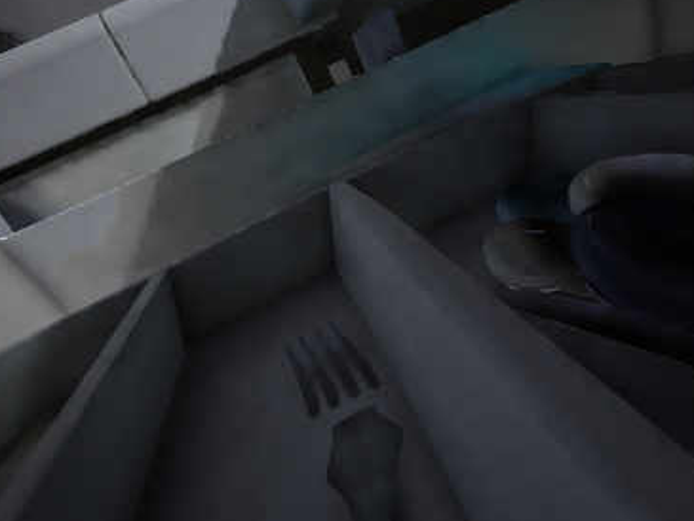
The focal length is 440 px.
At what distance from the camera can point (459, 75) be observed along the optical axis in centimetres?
28.9

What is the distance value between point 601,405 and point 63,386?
19.7cm

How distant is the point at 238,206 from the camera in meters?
0.290

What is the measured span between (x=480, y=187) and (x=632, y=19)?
223 millimetres

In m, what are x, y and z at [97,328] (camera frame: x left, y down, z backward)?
(0.094, 0.026, -0.177)

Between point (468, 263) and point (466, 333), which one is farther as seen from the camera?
point (468, 263)

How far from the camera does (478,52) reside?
0.286 metres

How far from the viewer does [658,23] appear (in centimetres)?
30.1

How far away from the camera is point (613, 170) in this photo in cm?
12.6

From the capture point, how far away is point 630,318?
7.0 cm

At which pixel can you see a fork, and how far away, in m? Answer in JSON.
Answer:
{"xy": [362, 455], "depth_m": 0.090}

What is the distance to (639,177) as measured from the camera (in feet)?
0.392

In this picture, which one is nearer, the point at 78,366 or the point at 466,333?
the point at 466,333

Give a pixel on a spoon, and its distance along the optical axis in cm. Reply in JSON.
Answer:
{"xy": [664, 261], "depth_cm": 8.7}

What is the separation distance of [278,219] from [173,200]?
12.8 centimetres

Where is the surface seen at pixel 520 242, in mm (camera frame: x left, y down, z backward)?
(-58, -6, -144)

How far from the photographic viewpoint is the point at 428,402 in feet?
0.269

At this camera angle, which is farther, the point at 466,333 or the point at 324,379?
the point at 324,379
